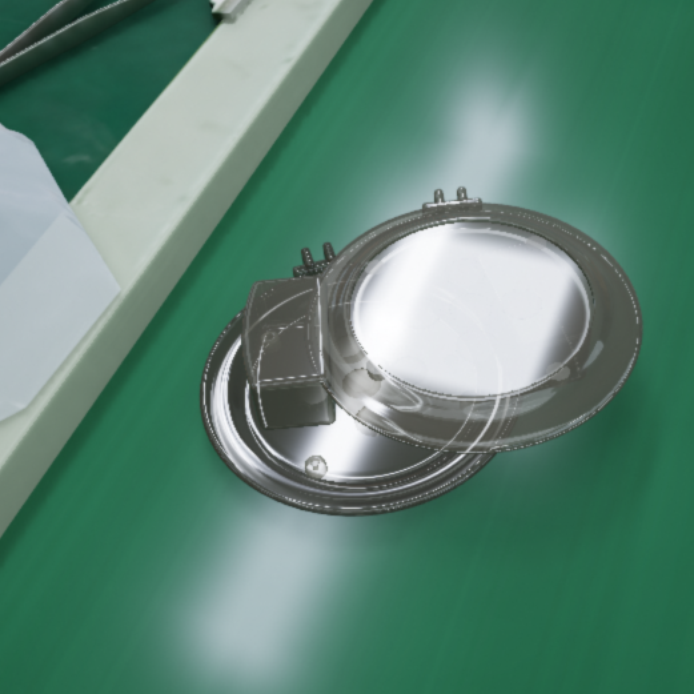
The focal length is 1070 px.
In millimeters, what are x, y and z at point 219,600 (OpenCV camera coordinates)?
(-32, 63, 268)

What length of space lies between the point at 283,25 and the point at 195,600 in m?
0.231

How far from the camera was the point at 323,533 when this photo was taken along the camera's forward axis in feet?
0.913

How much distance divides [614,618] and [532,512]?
3.5 centimetres

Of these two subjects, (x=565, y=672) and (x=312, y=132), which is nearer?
(x=565, y=672)

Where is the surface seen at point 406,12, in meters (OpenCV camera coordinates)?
(0.025, -0.137, 0.438)

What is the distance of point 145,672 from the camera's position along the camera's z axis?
257mm

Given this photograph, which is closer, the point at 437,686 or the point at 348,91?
the point at 437,686

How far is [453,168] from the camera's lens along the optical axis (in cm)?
37.0

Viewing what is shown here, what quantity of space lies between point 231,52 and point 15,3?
109 millimetres

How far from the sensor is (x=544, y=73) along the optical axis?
40.2cm

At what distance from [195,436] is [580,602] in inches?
4.52

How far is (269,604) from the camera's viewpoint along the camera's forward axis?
0.873 feet

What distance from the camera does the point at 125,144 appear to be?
0.366 metres

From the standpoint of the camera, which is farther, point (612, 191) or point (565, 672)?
point (612, 191)

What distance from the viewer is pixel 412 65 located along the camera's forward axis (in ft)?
1.355

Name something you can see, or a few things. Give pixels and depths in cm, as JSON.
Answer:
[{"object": "grey-brown metallic component", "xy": [473, 329], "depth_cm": 28.2}, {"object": "metal tweezers", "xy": [13, 60], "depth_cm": 40.1}]

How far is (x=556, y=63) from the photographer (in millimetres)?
406
